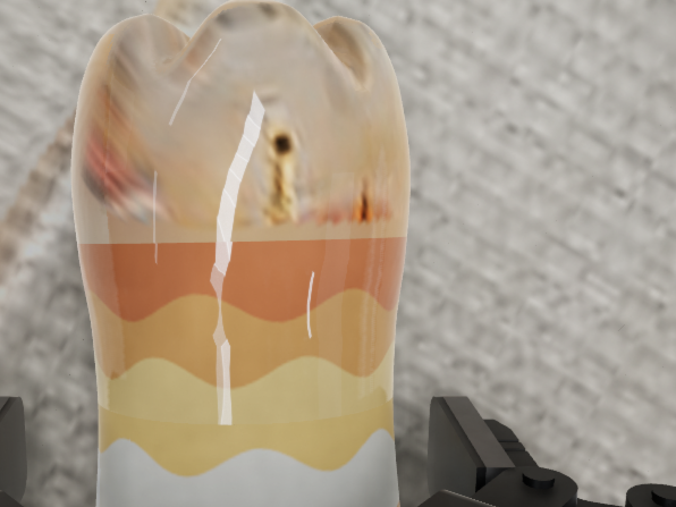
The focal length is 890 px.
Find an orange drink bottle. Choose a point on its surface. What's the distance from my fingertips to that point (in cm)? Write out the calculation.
Where the fingertips would meet: pixel (227, 428), depth ≈ 19.5 cm
Orange drink bottle: pixel (276, 287), depth ≈ 15.5 cm
Forward = object depth - fingertip depth = 15.5 - 19.5 = -4.0 cm
Right of the fingertips ≈ 0.9 cm
Down from the fingertips ≈ -3.1 cm
Distance = √(forward² + right² + down²) = √((-4.0)² + 0.9² + (-3.1)²) = 5.1 cm
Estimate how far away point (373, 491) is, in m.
0.17
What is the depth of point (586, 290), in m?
0.22
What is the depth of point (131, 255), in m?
0.16
